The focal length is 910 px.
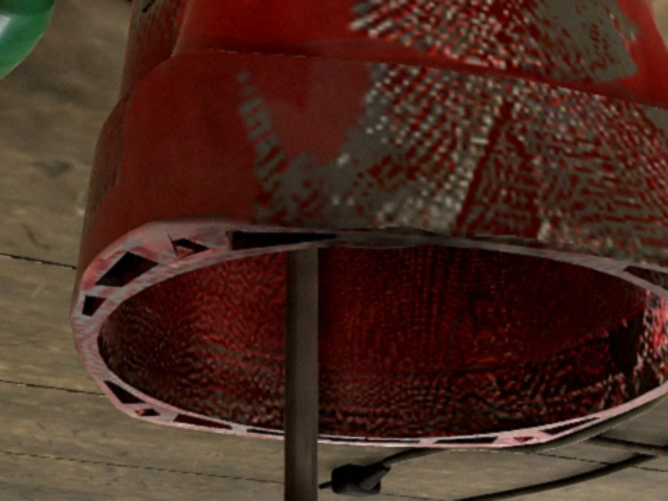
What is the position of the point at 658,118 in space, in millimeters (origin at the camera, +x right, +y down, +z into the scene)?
(30, -12, 84)

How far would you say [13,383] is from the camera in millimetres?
464

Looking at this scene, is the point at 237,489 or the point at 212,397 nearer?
the point at 212,397

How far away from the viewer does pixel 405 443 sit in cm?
12.9

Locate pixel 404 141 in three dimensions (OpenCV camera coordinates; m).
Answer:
(0.006, -0.009, 0.076)

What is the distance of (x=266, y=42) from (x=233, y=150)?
0.014 metres

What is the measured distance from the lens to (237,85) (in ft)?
0.251

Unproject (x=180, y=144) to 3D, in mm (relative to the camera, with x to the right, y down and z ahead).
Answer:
(-13, -9, 74)

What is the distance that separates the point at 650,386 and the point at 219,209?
0.061 m

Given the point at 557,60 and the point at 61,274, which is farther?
the point at 61,274

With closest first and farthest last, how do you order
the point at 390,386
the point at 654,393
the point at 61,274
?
the point at 654,393, the point at 390,386, the point at 61,274

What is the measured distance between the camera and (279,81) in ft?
0.253

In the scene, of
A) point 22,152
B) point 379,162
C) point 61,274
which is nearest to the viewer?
point 379,162

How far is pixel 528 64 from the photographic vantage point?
8.3 cm

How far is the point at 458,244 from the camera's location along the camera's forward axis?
74 millimetres

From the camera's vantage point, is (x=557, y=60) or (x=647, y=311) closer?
(x=557, y=60)

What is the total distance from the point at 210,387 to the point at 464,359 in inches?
1.41

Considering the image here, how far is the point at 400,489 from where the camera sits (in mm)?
676

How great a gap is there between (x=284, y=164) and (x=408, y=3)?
2.1 cm

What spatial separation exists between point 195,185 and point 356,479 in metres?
0.549

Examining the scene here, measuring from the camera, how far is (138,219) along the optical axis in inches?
2.88

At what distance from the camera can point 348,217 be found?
0.072 m
